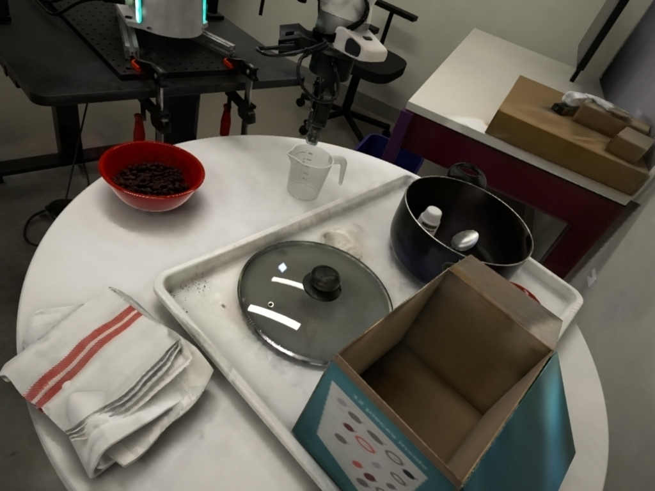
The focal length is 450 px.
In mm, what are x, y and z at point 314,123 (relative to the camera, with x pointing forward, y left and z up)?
(800, 23, 216)

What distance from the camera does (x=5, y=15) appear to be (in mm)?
721

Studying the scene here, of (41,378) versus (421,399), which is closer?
(41,378)

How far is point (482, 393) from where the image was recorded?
0.615 meters

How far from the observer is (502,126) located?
1399 mm

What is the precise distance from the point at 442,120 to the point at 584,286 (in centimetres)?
70.3

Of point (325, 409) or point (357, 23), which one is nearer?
point (325, 409)

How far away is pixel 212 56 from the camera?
102.6 centimetres

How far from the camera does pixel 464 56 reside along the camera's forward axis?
6.810 feet

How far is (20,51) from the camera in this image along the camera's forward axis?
2.756 feet

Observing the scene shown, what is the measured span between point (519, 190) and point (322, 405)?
1237mm

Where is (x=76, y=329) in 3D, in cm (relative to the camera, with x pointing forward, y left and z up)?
(51.6, 28.6, -9.6)

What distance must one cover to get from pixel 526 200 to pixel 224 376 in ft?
4.090

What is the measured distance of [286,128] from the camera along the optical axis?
8.781 ft

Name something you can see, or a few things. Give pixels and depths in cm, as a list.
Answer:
- red bowl (116,160): 76.1 cm
- white towel (122,363): 49.6 cm
- glass pot lid (322,318): 64.4 cm
- spoon (464,240): 91.7 cm
- clear measuring cup (306,181): 85.6 cm
- flat cardboard box (517,124): 137.9 cm

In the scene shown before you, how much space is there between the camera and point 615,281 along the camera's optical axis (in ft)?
4.217

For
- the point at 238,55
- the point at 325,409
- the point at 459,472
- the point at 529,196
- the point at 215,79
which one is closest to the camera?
the point at 459,472

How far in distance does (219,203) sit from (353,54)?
342 millimetres
